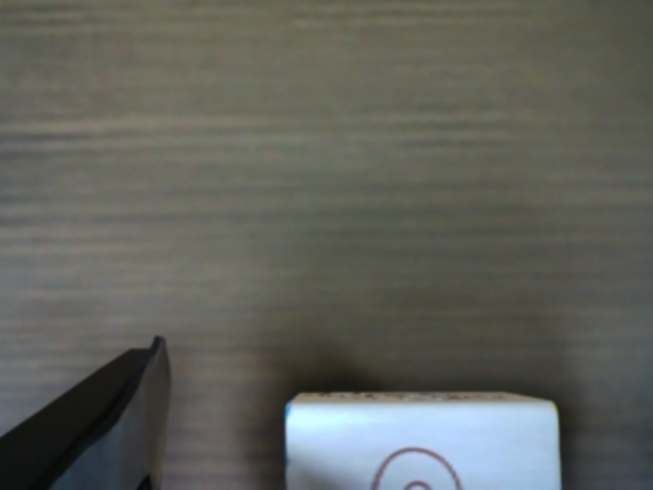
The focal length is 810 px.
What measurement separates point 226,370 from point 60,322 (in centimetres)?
2.6

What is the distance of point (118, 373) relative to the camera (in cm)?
8.9

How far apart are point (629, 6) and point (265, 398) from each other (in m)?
0.083

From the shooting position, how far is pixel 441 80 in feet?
0.411

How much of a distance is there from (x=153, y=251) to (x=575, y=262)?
6.3 centimetres

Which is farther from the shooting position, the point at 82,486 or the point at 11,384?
the point at 11,384

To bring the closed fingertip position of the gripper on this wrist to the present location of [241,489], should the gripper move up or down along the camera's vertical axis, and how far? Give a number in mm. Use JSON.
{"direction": "down", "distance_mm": 18}

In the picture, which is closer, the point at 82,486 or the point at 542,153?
the point at 82,486

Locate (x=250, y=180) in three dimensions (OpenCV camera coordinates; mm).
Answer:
(-12, -10, 123)

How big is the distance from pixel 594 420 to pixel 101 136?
0.085 metres

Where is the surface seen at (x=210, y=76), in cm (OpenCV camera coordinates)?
(-1.8, -2.6, 12.6)

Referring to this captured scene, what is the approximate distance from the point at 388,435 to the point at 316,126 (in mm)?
54

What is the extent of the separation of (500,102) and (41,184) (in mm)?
71

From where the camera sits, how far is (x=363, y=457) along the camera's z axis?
0.289ft

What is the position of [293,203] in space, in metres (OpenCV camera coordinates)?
(-0.005, -0.006, 0.123)

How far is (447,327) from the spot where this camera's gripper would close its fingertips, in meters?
0.021

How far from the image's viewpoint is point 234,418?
0.118 metres

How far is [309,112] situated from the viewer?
0.125 metres

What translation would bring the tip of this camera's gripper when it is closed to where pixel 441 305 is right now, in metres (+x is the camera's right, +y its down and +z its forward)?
(0.006, -0.008, 0.020)

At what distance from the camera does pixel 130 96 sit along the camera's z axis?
4.93 inches

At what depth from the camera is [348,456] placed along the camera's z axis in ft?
0.289

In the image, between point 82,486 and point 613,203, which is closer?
point 82,486

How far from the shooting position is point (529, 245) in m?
0.121

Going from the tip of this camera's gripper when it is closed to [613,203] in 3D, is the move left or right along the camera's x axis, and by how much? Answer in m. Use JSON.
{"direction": "right", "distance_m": 0.032}

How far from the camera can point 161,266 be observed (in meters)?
0.122
